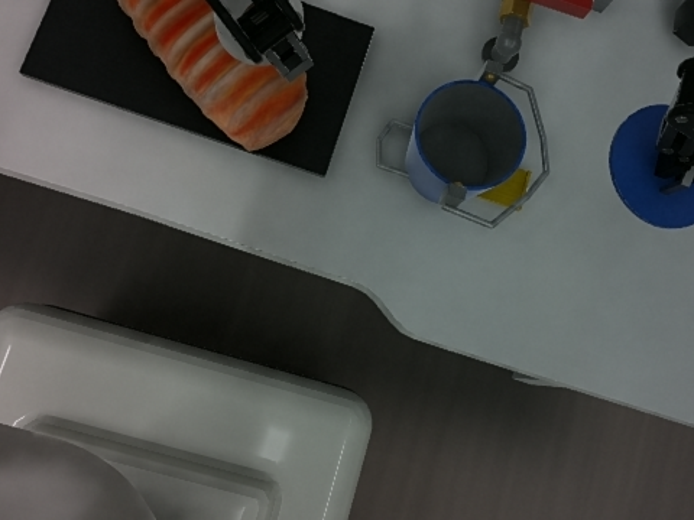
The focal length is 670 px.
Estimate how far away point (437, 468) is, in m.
1.148
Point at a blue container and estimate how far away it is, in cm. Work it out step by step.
Position in the image: (461, 136)
Edges: (429, 200), (519, 80)
Size in pixels = sqrt((519 - 429)^2 + (200 - 80)^2) = 150 px
Physical size ≈ 9.0 cm
Depth = focal length * physical size / size in pixels = 670 * 9.0 / 150 = 40.2 cm
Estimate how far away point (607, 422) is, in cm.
120.1
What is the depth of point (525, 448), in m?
1.174
